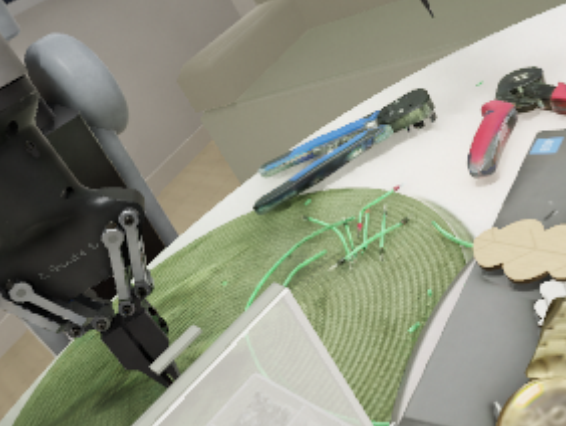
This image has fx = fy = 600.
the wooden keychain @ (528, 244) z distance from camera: 0.306 m.
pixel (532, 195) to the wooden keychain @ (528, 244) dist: 0.054 m.
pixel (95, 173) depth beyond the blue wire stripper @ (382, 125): 0.165 m.
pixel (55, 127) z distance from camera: 0.709 m.
